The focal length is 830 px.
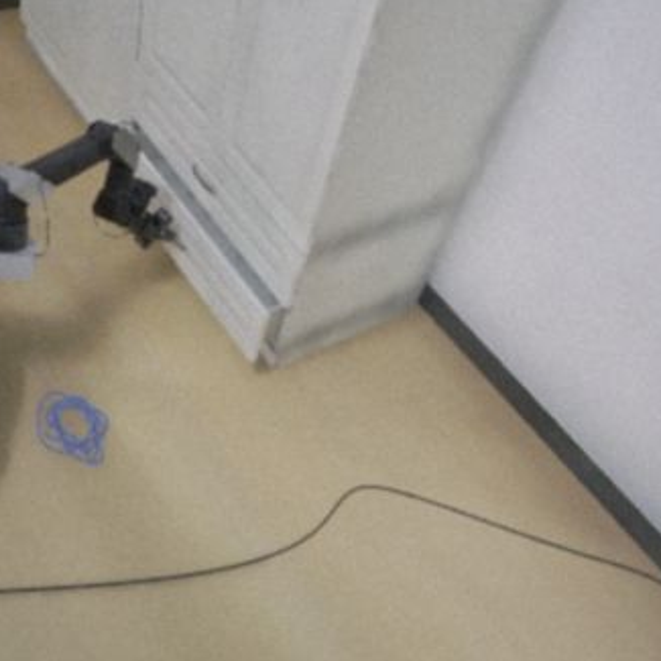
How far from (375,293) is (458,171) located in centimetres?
41.9

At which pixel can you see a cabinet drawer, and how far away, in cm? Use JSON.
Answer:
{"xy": [234, 210], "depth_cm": 203.7}

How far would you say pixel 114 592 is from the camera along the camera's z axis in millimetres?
1760

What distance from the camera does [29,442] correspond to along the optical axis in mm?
1925

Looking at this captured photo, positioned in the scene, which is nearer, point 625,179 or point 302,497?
point 625,179

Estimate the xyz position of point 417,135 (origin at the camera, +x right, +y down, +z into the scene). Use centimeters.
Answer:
(19.3, -43.1, 179.0)

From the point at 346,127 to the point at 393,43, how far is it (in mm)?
189

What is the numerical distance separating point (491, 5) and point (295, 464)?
45.21 inches

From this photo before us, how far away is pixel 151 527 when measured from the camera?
1865 mm

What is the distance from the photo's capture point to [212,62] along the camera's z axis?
75.25 inches

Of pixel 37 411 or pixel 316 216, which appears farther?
pixel 37 411

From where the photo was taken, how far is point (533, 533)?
82.02 inches

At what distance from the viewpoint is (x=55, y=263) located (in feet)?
7.457

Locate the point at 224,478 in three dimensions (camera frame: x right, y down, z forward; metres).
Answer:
(-0.248, 0.347, 1.981)

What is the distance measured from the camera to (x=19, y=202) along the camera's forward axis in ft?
5.350

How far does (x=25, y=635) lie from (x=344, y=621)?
646mm

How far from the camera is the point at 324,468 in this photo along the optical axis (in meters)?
2.061

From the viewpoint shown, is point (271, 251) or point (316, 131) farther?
point (271, 251)
